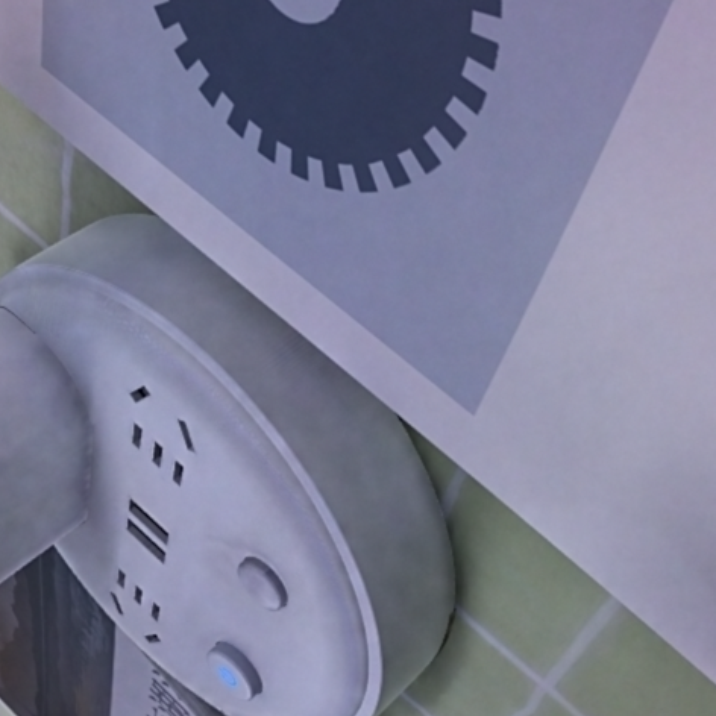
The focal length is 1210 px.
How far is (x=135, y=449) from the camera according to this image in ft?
0.859

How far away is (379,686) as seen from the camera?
9.92 inches

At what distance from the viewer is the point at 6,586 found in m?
0.428

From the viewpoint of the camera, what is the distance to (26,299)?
0.263 metres

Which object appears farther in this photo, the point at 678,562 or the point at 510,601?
the point at 510,601

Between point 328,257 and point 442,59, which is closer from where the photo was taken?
point 442,59

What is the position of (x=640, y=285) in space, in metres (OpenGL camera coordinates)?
(0.037, 0.009, -0.159)

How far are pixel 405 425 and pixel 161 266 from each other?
5.9 centimetres

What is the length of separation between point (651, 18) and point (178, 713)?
0.297 meters

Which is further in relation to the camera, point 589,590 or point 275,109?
point 589,590

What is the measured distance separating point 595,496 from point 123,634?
0.752ft

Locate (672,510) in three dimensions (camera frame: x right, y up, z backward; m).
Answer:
(0.046, -0.022, -0.174)

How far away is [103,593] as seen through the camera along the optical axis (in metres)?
0.319

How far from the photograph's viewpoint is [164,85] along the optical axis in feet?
0.667

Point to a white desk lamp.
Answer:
(317, 498)

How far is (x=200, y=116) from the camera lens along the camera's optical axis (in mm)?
201

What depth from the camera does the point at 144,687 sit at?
38.6 cm

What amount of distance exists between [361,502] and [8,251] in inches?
5.53
